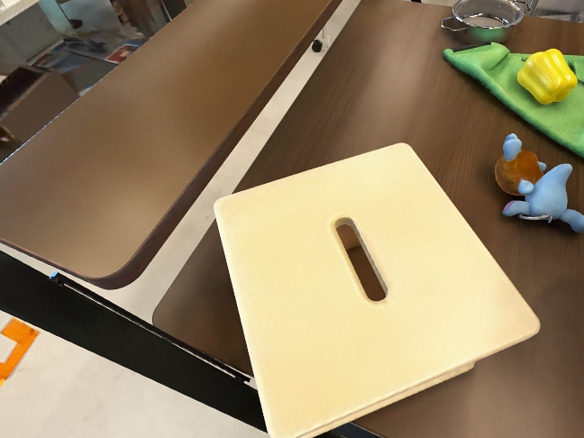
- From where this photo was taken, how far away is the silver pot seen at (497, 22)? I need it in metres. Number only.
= 0.521
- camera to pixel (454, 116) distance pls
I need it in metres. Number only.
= 0.419
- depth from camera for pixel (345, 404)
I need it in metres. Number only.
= 0.168
